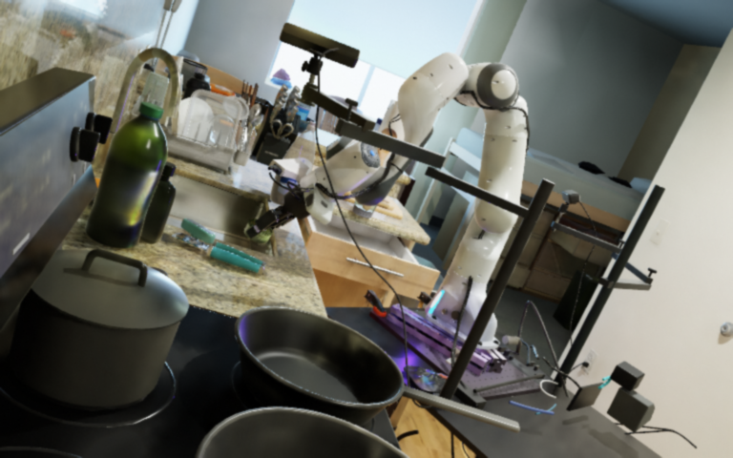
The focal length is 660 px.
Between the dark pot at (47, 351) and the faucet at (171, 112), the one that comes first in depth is the dark pot.
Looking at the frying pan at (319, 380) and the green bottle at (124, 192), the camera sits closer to the frying pan.
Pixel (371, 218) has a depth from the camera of 2.39 m.
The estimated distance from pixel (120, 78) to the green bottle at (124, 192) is 0.82 m.
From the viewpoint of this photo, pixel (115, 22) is 1.50 m away.
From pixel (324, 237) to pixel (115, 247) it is 0.89 m.
